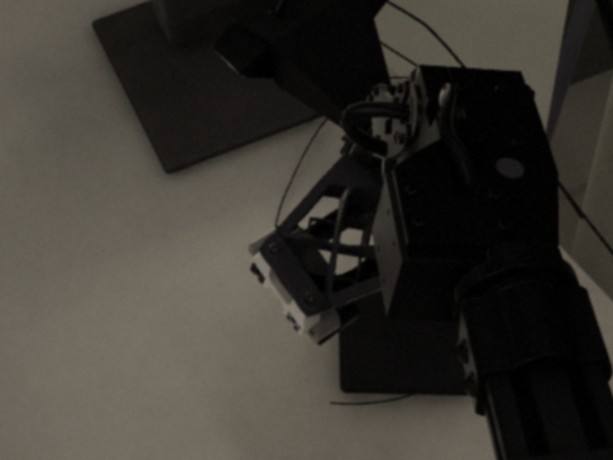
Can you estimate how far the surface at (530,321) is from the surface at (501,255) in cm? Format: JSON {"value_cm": 2.8}
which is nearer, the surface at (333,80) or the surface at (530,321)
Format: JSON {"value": "surface at (530,321)"}
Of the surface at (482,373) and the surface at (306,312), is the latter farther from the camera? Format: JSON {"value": true}
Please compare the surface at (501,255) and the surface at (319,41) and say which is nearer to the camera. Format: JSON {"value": "surface at (501,255)"}
